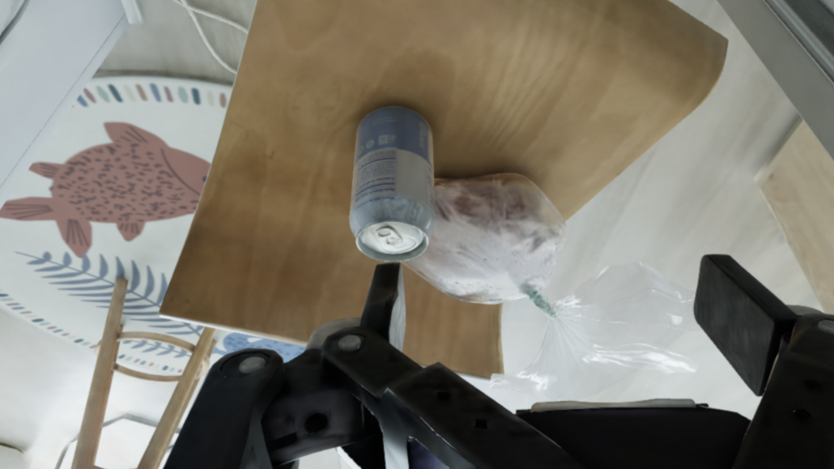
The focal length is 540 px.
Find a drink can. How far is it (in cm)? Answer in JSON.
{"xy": [393, 199], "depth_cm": 38.8}
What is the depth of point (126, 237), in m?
1.470
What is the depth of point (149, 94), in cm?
111.7
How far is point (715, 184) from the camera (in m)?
1.407
